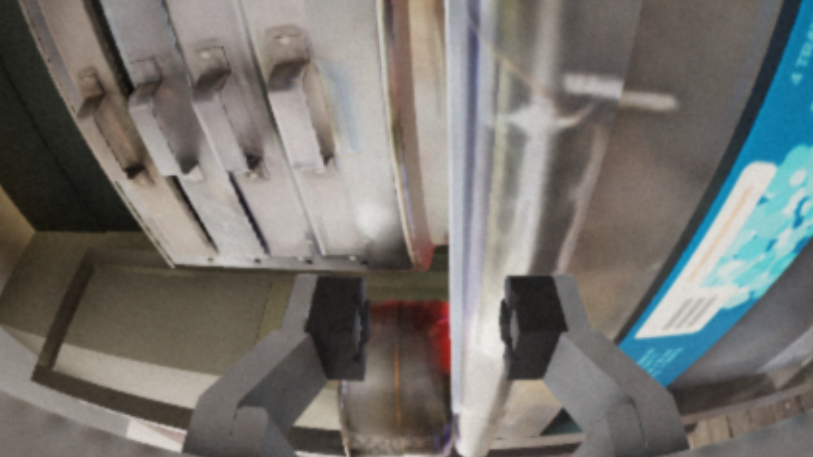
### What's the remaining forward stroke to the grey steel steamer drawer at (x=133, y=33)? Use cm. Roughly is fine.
Approximately 18 cm

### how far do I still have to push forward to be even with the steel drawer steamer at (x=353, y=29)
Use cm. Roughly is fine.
Approximately 18 cm

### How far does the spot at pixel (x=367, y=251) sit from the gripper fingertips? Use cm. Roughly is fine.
Approximately 29 cm

